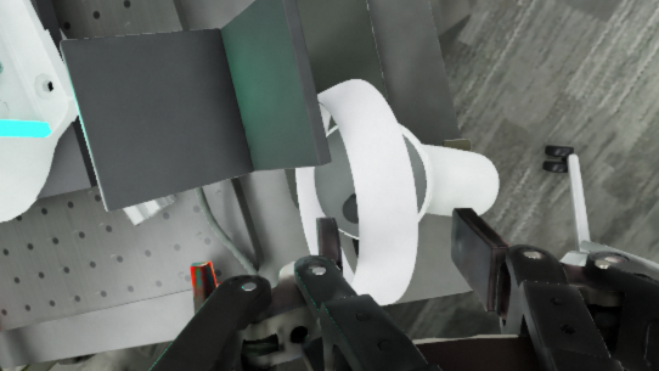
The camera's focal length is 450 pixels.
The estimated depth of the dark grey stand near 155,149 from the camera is 17.3 centimetres.
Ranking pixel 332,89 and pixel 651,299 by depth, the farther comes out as pixel 332,89.
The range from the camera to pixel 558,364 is 8.1 centimetres.
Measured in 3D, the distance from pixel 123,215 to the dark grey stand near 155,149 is 19.3 centimetres.
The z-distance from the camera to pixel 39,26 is 28.3 centimetres.
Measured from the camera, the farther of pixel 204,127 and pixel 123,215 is pixel 123,215.
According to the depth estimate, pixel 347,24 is 29.1 centimetres from the camera.
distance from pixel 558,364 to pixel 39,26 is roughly 33.1 centimetres
